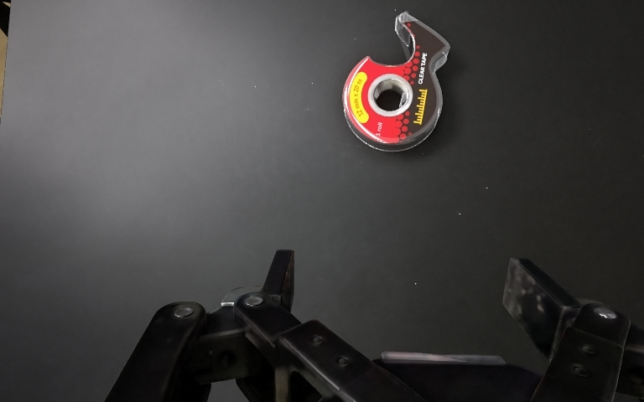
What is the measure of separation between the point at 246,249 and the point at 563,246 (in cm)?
21.4

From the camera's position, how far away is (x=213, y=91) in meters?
0.296

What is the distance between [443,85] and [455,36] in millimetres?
38

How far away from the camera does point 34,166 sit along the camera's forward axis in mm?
305

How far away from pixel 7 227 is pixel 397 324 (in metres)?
0.306

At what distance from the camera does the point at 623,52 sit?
265 mm

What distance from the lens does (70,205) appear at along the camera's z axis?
29.8 cm

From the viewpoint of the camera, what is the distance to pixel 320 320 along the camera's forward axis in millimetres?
267

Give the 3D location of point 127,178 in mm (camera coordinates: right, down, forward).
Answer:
(-148, -17, 295)

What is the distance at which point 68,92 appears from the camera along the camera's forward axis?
310 mm

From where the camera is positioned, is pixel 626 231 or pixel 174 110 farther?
pixel 174 110

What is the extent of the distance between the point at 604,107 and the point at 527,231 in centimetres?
10.0

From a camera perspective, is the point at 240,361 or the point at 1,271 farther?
the point at 1,271

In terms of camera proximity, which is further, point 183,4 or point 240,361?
point 183,4

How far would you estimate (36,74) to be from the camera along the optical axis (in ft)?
1.033

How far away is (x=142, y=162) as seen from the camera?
0.969 feet

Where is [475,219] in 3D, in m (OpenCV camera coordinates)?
(0.104, 0.013, 0.263)

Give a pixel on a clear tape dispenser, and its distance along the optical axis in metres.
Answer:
[407,125], 0.260 metres
